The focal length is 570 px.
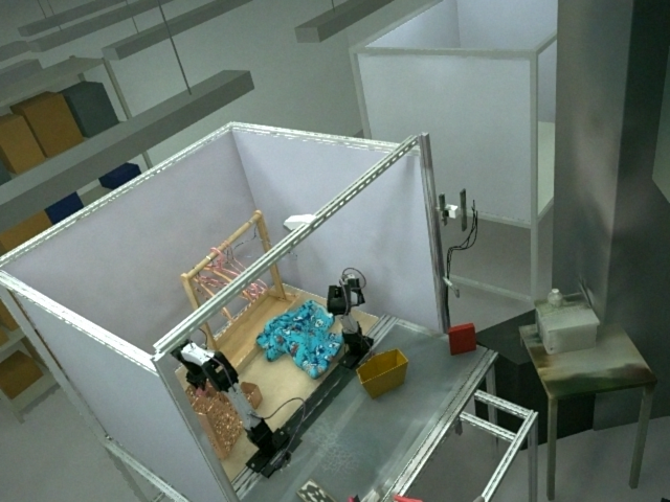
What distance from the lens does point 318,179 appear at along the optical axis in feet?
8.527

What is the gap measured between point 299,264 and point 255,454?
3.624 feet

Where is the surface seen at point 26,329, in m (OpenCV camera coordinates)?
(-1.200, 0.308, 2.224)

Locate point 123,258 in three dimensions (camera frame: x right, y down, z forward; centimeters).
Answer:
(-92.5, 3.4, 249.3)

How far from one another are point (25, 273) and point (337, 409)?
1.348 meters

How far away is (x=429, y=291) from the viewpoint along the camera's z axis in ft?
8.381

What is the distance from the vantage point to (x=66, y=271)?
2.305 meters

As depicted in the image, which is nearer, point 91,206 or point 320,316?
point 91,206

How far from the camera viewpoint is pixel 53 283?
7.467 feet

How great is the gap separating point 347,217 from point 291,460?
1075mm

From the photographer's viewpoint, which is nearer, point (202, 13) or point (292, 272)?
point (202, 13)

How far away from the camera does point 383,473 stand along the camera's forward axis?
6.990 feet

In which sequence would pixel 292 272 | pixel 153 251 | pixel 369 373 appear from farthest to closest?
pixel 292 272 → pixel 153 251 → pixel 369 373

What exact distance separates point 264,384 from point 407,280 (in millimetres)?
812

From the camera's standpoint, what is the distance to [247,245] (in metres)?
3.063

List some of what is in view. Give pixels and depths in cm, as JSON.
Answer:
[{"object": "yellow storage bin", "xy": [379, 377], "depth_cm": 235.5}, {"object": "red carton", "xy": [466, 342], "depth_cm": 250.2}, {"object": "blue patterned garment", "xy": [308, 320], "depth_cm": 288.1}]

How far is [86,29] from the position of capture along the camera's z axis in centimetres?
209.3

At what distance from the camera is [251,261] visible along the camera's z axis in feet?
10.224
